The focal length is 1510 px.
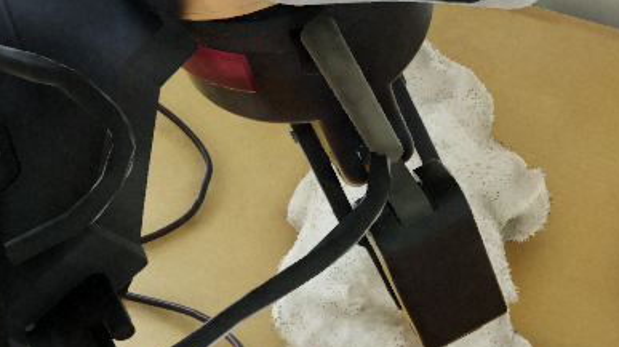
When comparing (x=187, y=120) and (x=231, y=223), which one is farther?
(x=187, y=120)

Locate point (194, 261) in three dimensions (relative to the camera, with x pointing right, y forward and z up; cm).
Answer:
(-5.2, 68.0, -4.0)

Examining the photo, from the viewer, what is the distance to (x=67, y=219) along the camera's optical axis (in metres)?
0.326

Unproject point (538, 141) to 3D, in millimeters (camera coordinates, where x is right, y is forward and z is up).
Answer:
(110, 732, 15)

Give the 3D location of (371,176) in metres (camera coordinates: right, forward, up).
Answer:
(0.014, 0.334, -0.001)

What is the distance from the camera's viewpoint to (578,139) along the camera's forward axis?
0.732 metres

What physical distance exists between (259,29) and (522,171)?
0.309 meters

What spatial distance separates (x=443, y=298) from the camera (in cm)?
41.7

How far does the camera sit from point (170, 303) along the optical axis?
65.2 cm

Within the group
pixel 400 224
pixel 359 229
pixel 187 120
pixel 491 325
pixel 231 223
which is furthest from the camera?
pixel 187 120

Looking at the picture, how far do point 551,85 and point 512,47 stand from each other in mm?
35

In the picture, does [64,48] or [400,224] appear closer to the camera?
[64,48]

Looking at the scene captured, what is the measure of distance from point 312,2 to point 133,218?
6.5 cm

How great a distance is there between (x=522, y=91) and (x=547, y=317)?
0.149m

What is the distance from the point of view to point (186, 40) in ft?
1.223

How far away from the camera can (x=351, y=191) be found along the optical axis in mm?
609

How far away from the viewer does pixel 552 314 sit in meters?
0.651

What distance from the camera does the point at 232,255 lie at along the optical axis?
0.683 meters

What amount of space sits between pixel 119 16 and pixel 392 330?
0.259 meters

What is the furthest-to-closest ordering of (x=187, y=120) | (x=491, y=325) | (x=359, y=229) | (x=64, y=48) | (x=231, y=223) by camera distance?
(x=187, y=120), (x=231, y=223), (x=491, y=325), (x=64, y=48), (x=359, y=229)

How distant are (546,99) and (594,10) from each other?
99mm

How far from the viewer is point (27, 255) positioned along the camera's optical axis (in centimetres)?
32.8

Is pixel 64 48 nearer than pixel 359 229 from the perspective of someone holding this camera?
No
